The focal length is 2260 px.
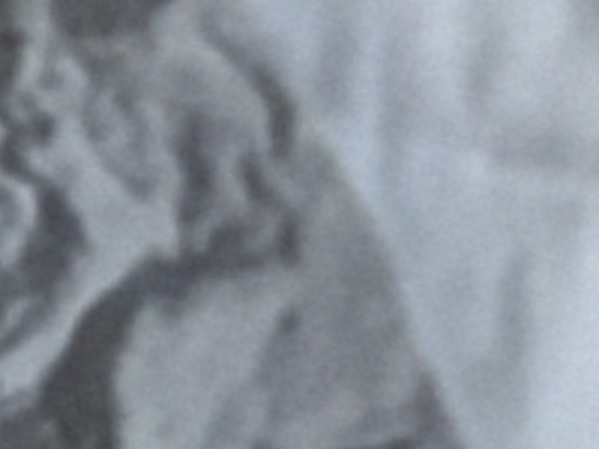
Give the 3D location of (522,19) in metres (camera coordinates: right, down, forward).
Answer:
(0.020, -0.018, 0.201)

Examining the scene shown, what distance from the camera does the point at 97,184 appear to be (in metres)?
0.20

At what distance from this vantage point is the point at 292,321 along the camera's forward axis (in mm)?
206

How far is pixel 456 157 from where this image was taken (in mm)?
203

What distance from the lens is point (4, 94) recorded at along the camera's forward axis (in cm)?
20.2

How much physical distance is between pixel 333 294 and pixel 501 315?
1.5cm

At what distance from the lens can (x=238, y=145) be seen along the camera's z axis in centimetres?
20.3

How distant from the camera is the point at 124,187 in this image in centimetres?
20.3

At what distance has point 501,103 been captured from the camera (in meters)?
0.20

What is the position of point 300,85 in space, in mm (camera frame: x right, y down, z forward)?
(0, -12, 202)

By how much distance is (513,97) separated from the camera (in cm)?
20.2

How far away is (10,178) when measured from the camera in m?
0.20

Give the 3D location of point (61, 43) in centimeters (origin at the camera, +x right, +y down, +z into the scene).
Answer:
(-2.1, -1.6, 20.1)
